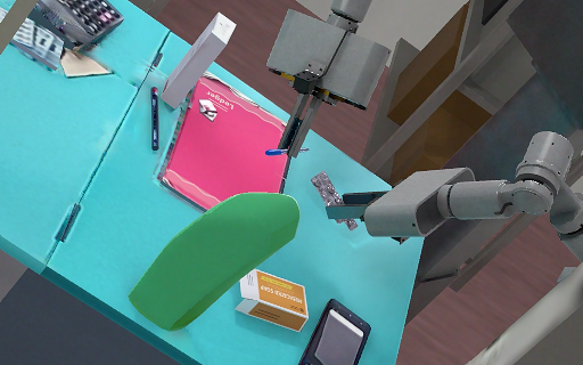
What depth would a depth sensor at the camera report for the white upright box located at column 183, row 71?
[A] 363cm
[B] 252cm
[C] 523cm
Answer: B
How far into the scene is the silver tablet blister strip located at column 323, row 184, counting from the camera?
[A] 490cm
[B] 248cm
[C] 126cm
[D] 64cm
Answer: B
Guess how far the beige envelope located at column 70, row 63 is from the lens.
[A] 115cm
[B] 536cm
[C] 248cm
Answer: C
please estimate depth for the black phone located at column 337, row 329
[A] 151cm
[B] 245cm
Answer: B
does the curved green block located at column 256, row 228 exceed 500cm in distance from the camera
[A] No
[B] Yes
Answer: A
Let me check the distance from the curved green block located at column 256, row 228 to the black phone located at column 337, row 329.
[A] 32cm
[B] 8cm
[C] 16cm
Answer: A
